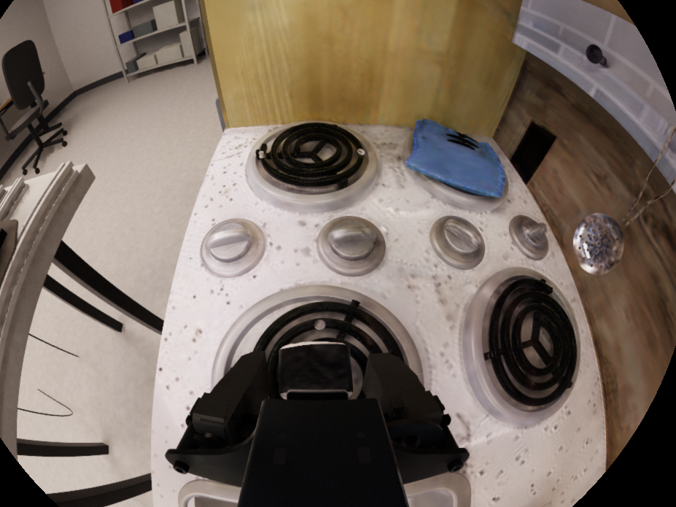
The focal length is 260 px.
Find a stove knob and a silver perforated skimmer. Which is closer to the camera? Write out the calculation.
Stove knob: at (238, 244), depth ≈ 19.0 cm
Silver perforated skimmer: at (608, 266), depth ≈ 11.0 cm
Depths: 11.0 < 19.0
Closer to the camera: silver perforated skimmer
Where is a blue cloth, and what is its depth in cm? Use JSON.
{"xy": [455, 166], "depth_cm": 23.2}
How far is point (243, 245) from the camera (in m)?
0.19
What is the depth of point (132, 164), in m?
1.24
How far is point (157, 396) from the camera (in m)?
0.13
